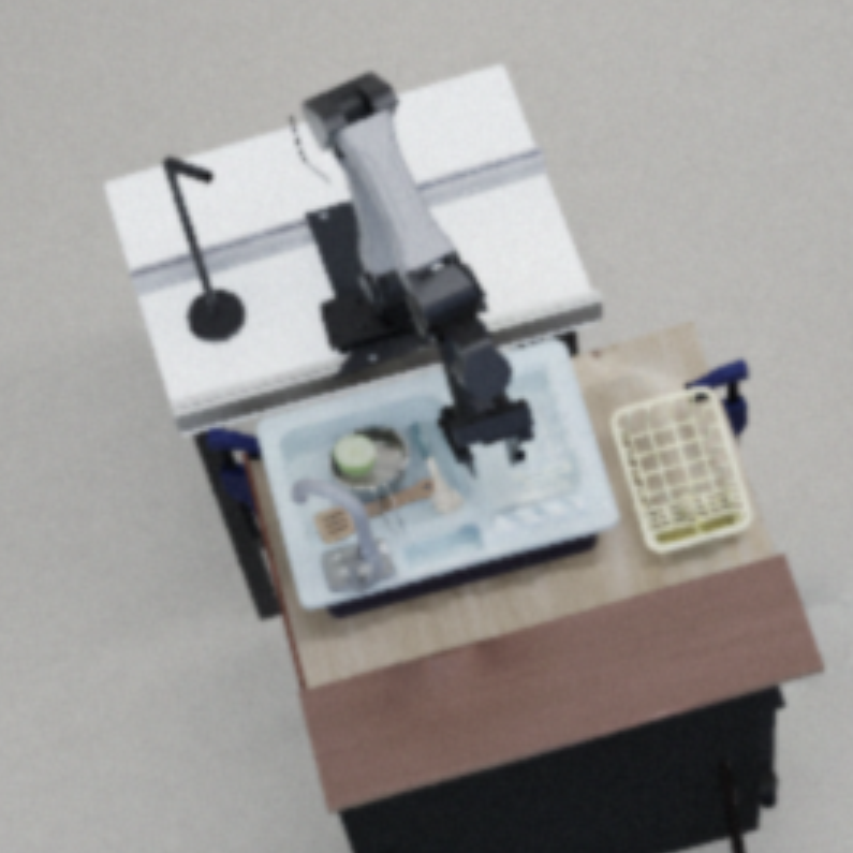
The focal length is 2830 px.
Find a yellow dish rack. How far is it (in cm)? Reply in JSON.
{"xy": [709, 526], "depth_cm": 344.5}
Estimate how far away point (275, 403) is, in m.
3.590
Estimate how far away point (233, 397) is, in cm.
355.7
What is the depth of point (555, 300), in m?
3.590
